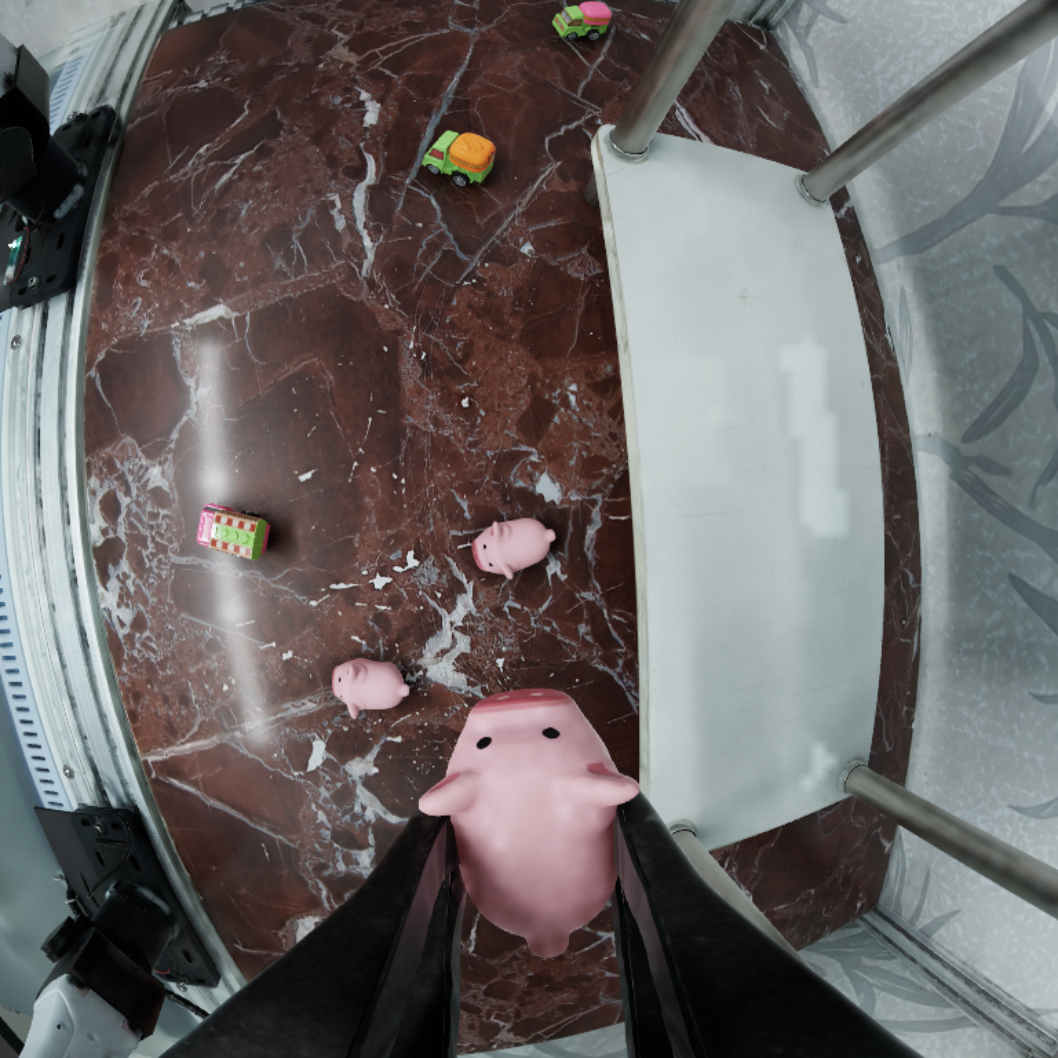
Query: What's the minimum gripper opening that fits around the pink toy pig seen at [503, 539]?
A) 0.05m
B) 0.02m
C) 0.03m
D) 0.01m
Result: C) 0.03m
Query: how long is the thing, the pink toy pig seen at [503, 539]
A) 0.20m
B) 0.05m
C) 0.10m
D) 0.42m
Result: B) 0.05m
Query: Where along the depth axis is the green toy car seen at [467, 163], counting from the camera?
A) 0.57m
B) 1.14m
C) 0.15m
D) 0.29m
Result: D) 0.29m
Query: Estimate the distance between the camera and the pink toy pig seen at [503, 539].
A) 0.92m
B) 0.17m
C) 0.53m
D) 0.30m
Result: D) 0.30m
